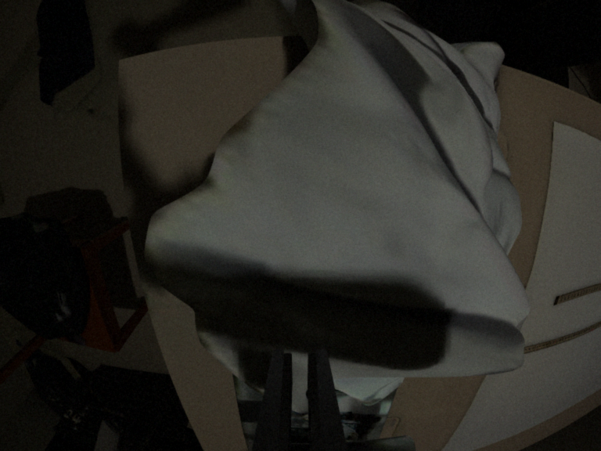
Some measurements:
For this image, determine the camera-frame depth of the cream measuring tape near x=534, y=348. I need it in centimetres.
34.6 cm
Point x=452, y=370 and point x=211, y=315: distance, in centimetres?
12.7 cm
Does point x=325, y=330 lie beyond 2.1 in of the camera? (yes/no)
yes
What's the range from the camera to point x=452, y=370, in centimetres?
11.4 cm
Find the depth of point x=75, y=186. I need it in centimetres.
107.3 cm
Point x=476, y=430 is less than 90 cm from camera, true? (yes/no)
yes
